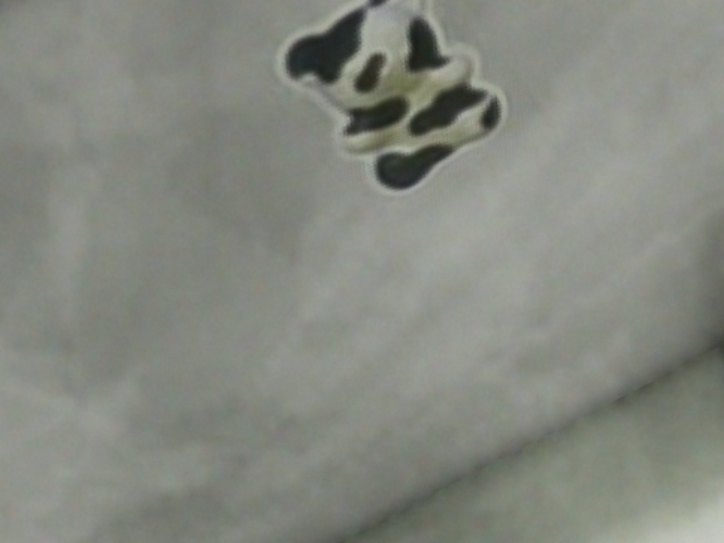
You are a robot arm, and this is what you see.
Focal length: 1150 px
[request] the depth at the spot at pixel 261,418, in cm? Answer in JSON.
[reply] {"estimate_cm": 30.5}
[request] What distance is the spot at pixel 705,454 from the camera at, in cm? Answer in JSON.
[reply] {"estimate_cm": 32.6}
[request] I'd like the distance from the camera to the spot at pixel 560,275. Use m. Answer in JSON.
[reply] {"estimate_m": 0.306}
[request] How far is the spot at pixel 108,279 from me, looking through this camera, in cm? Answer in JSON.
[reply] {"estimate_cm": 26.1}
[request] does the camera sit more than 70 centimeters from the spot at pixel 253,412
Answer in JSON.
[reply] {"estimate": false}
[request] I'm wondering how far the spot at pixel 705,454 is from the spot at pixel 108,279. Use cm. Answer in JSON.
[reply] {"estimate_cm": 17.6}
